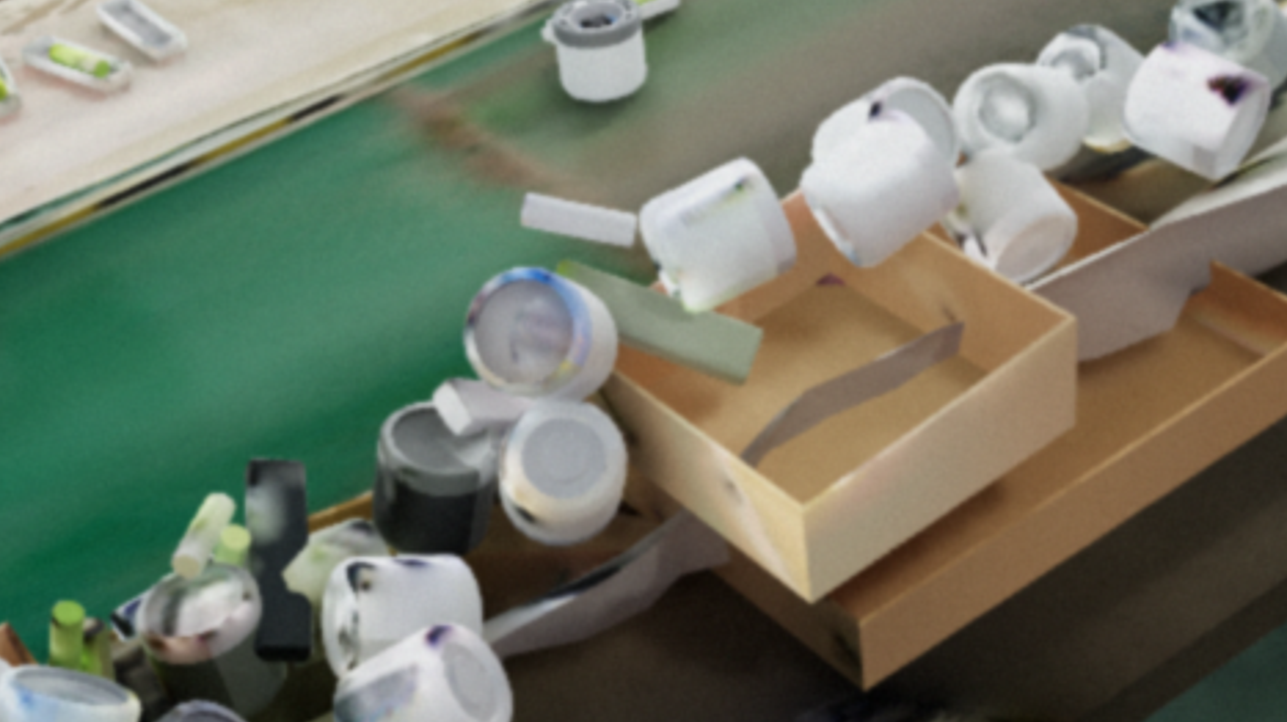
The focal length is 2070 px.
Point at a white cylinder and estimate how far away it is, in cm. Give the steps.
Location: (555, 340)
Edge pixels: (468, 309), (612, 366)
Size in the image = √((612 - 468)² + (366 - 309)²) = 155 px
True size ≈ 7.3 cm
Distance = focal length · true size / size in the image = 2070 · 7.3 / 155 = 97.5 cm
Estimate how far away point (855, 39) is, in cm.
139.2
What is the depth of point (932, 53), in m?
1.363
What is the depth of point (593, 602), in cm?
94.8
